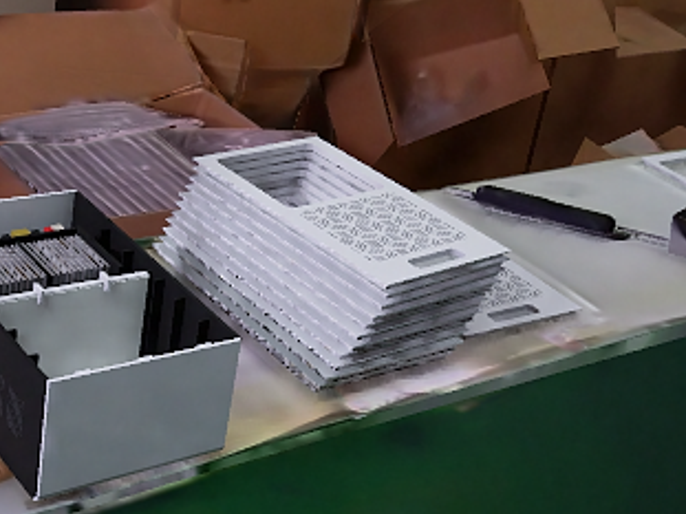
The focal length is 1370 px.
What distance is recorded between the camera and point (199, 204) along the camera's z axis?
5.364 ft

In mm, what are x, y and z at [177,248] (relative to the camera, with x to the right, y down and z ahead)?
(-199, -11, 1648)

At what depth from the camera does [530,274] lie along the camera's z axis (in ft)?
5.92

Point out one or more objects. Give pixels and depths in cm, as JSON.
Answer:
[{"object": "enclosure", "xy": [115, 345], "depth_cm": 140.3}]

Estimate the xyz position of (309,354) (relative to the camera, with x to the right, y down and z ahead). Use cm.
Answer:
(-3.6, 10.5, 148.2)

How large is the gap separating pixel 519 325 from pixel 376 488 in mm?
400

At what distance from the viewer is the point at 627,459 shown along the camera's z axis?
4.885 feet

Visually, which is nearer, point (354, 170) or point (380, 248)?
point (380, 248)

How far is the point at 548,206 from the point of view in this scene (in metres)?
1.96

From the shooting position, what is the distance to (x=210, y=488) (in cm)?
131.6

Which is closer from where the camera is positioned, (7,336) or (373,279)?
(7,336)

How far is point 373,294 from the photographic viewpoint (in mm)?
1457

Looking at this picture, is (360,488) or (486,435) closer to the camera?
(360,488)

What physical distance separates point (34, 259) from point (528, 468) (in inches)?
21.85

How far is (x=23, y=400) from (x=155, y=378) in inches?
4.68

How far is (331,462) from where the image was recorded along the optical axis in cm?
138.9

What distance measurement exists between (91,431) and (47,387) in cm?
7.4

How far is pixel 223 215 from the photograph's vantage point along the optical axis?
5.278 ft
